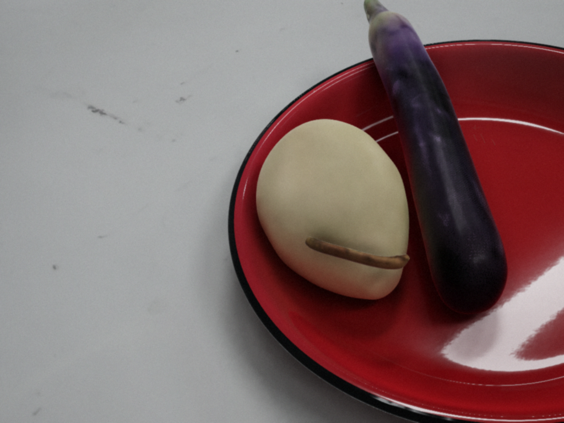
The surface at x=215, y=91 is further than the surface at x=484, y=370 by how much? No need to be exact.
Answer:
Approx. 17 centimeters.
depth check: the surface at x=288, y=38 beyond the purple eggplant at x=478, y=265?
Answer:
Yes.
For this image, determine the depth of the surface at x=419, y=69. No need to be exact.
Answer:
Approx. 35 centimeters.
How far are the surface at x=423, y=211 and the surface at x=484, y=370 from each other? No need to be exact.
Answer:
Approx. 8 centimeters.
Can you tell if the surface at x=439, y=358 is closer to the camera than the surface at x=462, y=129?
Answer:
Yes.
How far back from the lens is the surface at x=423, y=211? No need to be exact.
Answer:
Approx. 31 centimeters.
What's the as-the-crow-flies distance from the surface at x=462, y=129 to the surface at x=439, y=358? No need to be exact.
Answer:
Approx. 15 centimeters.
